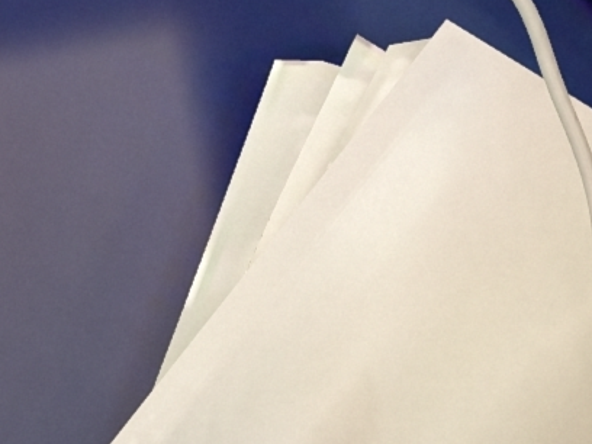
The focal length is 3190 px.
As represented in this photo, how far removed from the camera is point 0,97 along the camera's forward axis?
2.639 ft

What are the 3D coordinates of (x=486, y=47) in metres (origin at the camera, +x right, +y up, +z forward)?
(0.044, 0.041, 0.745)

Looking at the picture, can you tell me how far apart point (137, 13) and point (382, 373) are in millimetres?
144

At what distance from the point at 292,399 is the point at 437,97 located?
0.266 feet

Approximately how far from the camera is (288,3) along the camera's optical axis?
812mm

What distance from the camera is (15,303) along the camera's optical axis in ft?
2.58

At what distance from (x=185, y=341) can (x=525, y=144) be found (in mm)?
102

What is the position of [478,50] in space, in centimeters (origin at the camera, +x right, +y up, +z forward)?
(4.2, 4.0, 74.6)

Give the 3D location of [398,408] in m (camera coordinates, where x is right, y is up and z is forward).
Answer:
(0.023, -0.041, 0.710)

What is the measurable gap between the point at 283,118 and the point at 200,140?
22 millimetres

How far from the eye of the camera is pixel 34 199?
79.5 cm

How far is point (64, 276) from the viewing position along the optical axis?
78.8cm

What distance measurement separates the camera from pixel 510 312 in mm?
713

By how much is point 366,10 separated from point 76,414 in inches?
5.05

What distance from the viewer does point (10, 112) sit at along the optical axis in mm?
803

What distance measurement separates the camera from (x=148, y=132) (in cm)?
80.0

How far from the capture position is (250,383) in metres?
0.72
